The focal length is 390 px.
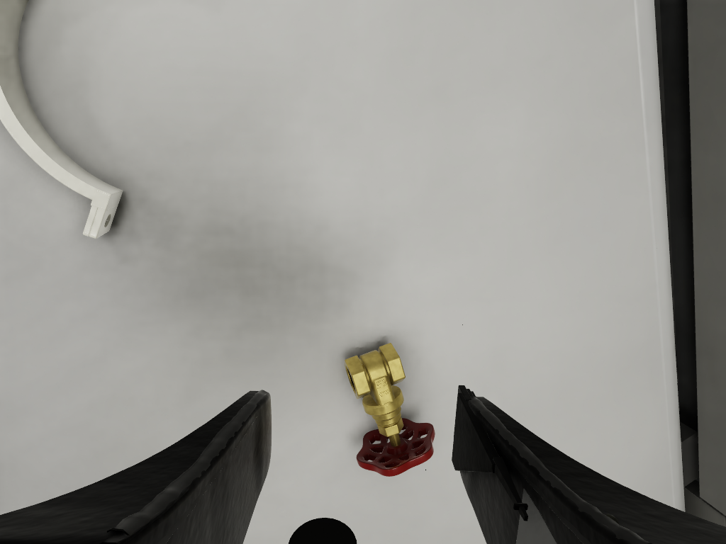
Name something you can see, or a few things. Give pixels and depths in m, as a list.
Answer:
- white pipe clamp (21, 110): 0.158 m
- brass gate valve (400, 452): 0.242 m

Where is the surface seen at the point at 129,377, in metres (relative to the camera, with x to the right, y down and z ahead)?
(-0.127, 0.057, 0.212)

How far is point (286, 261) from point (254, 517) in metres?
0.178

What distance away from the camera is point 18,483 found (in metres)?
0.210

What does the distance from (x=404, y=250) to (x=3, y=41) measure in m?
0.202

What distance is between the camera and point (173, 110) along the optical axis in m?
0.184

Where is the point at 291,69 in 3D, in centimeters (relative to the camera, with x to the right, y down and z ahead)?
(-3.5, -10.1, 19.4)

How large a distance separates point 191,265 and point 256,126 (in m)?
0.079

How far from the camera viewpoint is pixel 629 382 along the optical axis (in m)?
0.341

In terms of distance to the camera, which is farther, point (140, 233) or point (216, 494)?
point (140, 233)

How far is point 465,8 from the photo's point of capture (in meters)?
0.211

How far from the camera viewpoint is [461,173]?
0.778 ft

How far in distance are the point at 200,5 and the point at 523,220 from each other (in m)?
0.217

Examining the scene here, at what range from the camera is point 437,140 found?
22.7 centimetres

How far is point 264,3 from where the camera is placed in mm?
183

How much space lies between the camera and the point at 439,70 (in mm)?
216

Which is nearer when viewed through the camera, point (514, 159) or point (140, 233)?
point (140, 233)

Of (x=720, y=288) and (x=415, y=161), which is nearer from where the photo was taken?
(x=415, y=161)
